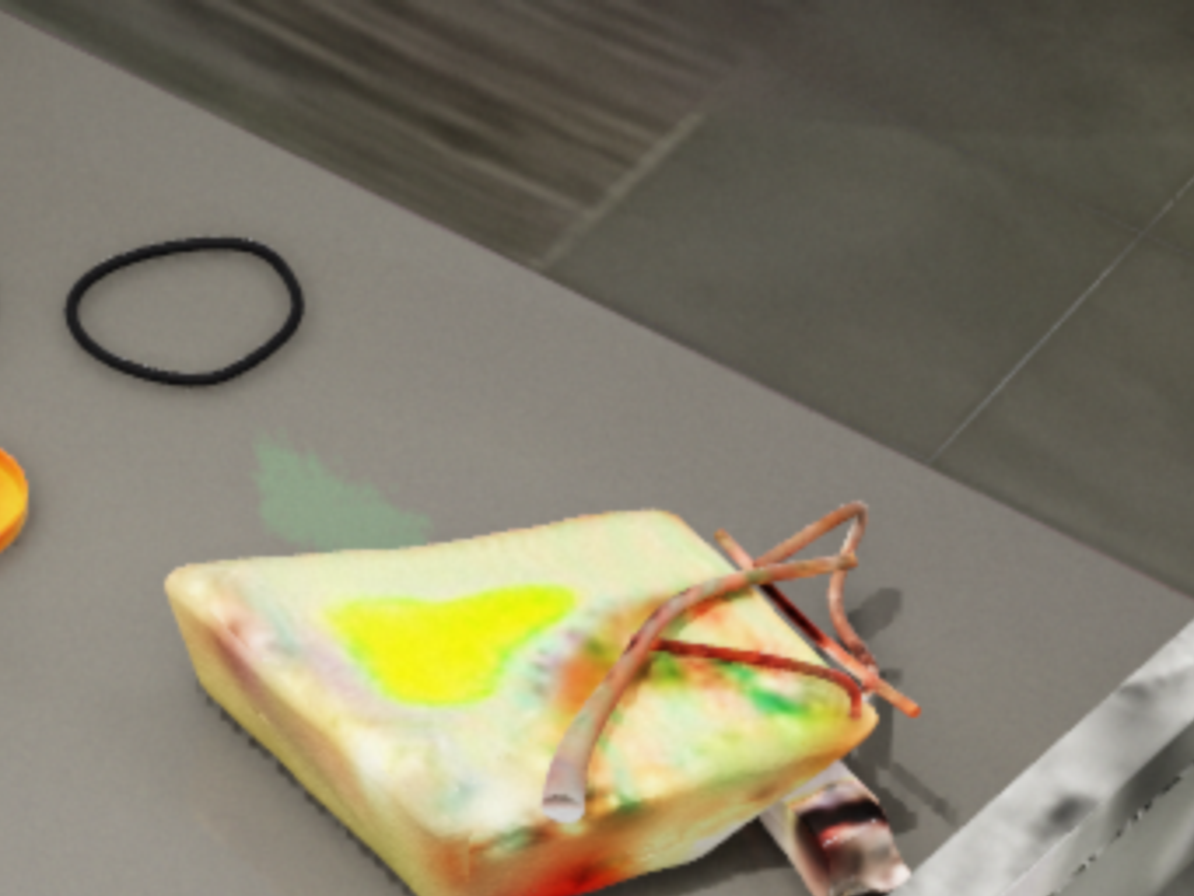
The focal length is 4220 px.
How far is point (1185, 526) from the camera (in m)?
3.040
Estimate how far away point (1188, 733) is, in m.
1.545
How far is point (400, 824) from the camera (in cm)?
159.5
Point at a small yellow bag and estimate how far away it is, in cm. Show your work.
Pixel: (484, 673)
Edges: (272, 752), (878, 676)
Size in pixels = sqrt((878 - 272)^2 + (752 - 676)^2) = 611 px
Real size ≈ 24.0 cm
Distance from the camera = focal length * real size / size in pixels = 4220 * 24.0 / 611 = 165.8 cm
